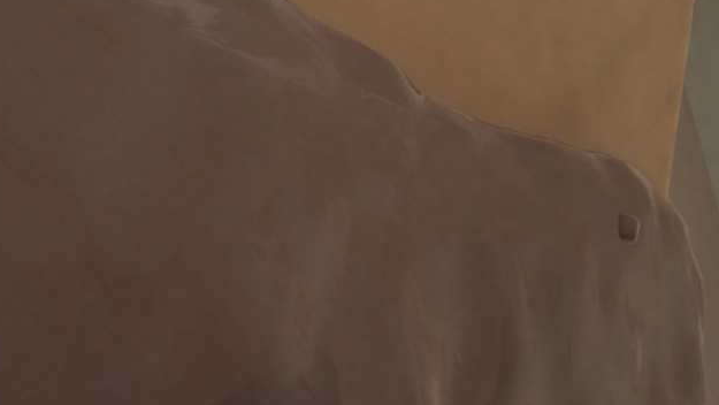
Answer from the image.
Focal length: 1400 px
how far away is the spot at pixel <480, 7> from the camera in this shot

around 14.8 cm

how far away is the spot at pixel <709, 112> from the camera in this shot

around 30.5 cm

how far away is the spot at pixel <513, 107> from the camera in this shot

around 15.1 cm

